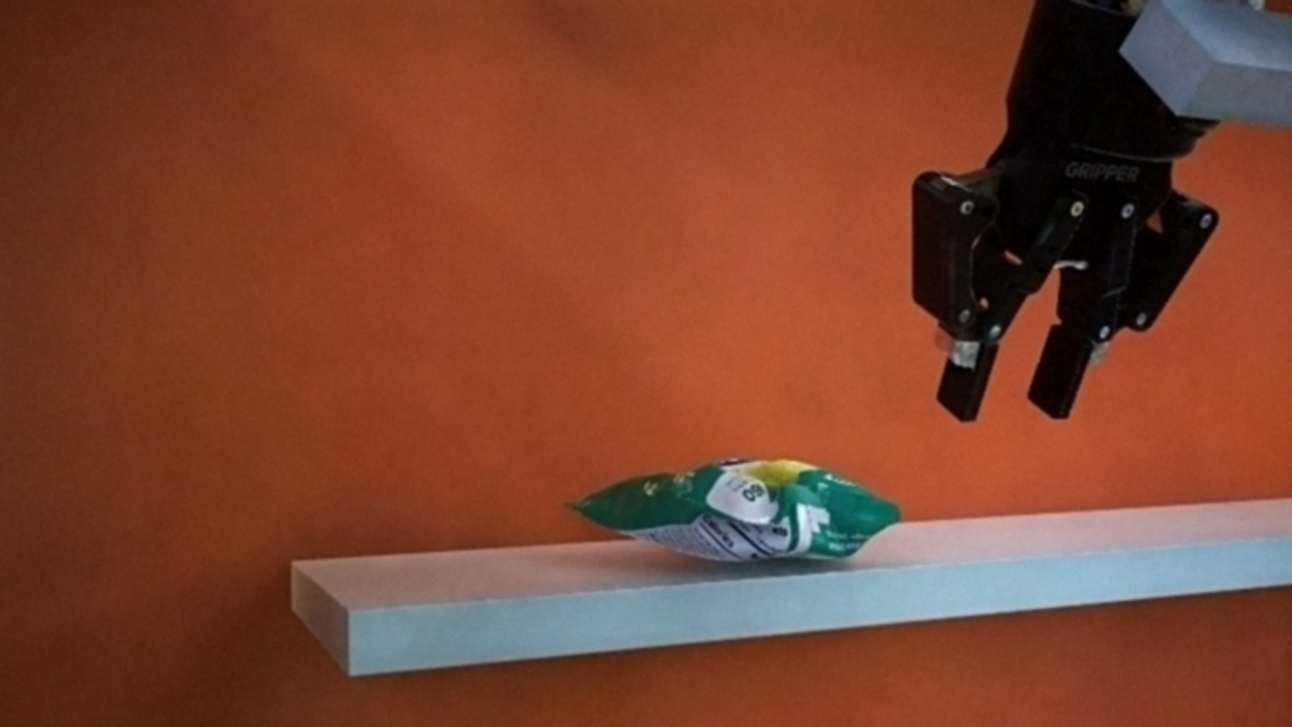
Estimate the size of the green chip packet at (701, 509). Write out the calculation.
True size ~ 17.5 cm
Edge pixels: (571, 509), (900, 509)
Size in pixels = 900 - 571 = 329 px
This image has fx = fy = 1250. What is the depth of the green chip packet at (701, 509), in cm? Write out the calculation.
Depth = focal length * true size / size in pixels = 1250 * 17.5 / 329 = 66.5 cm
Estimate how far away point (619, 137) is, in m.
0.762
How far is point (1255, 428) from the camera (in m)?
0.961
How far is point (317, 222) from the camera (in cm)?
69.5
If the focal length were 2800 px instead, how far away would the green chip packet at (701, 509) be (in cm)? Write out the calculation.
Depth = focal length * true size / size in pixels = 2800 * 17.5 / 329 = 148.9 cm
